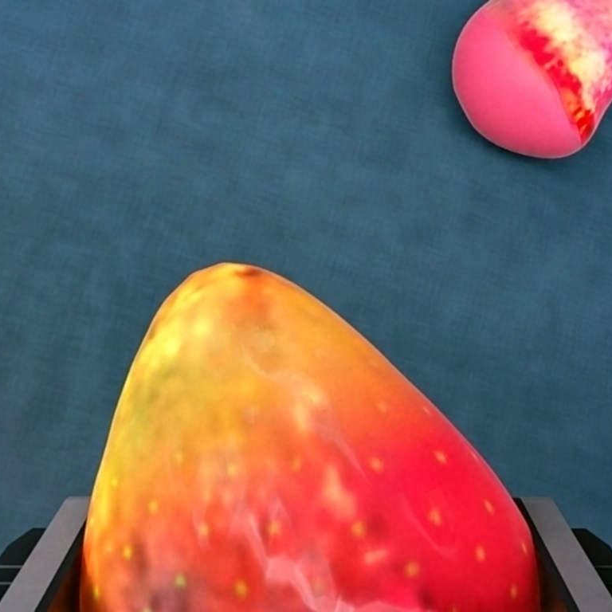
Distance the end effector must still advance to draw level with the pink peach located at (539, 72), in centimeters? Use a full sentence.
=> Moving straight along its axis, the tool tip reaches the level of the pink peach located at (539, 72) after 20.9 centimeters.
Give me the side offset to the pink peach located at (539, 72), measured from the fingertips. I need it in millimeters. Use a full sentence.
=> The left/right displacement of the pink peach located at (539, 72) relative to the tool tip is 92 millimeters right.
